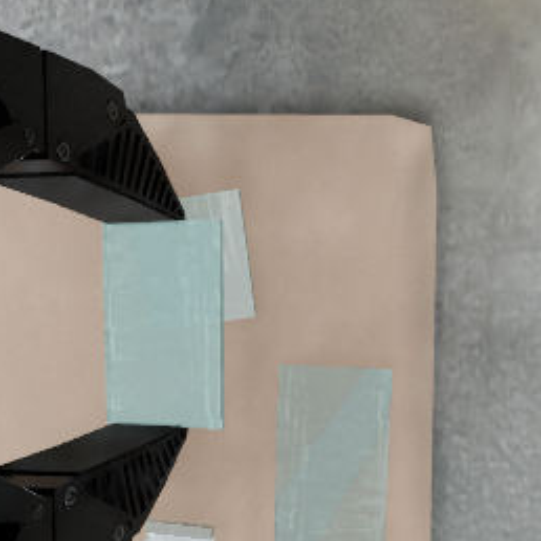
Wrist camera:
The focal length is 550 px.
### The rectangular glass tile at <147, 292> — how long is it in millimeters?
71 millimeters

